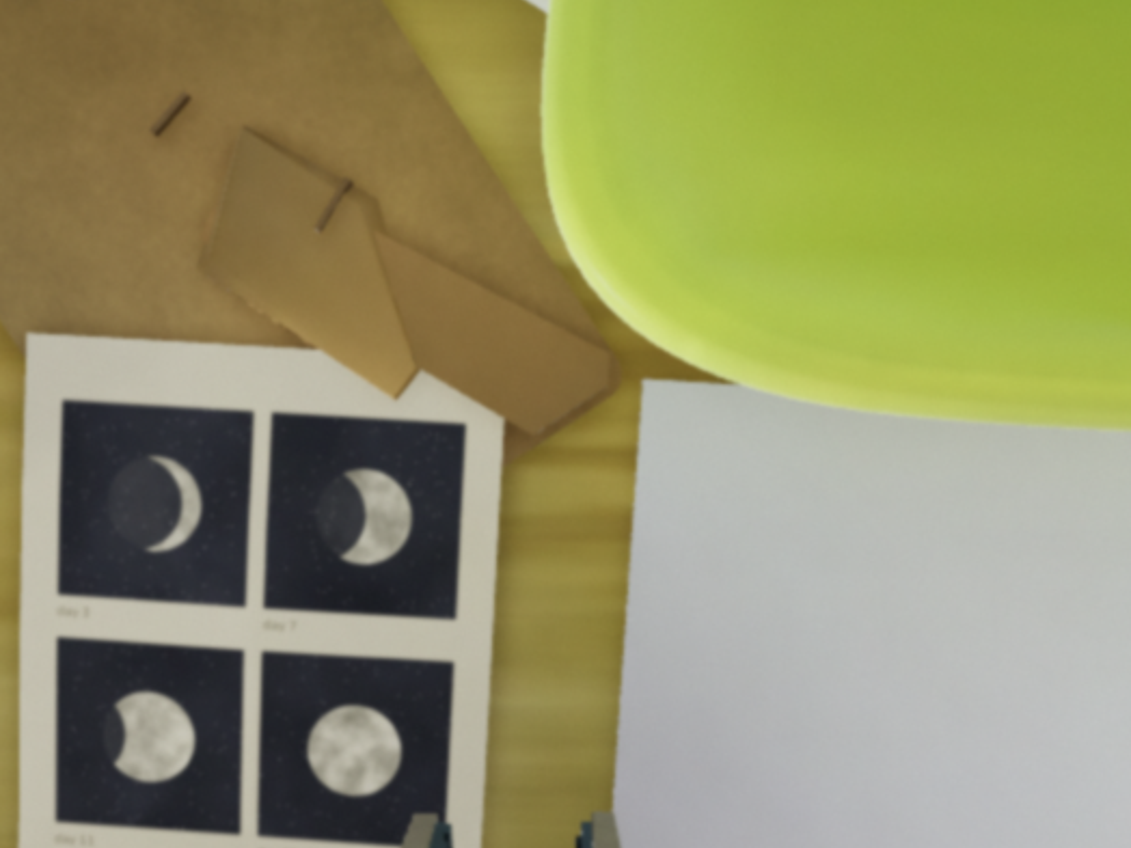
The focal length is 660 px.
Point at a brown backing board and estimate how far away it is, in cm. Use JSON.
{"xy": [229, 87], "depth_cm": 21.0}
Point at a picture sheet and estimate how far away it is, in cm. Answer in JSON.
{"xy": [236, 523], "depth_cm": 21.3}
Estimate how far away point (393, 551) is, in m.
0.213
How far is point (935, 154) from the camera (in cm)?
13.9
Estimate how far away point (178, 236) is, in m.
0.212
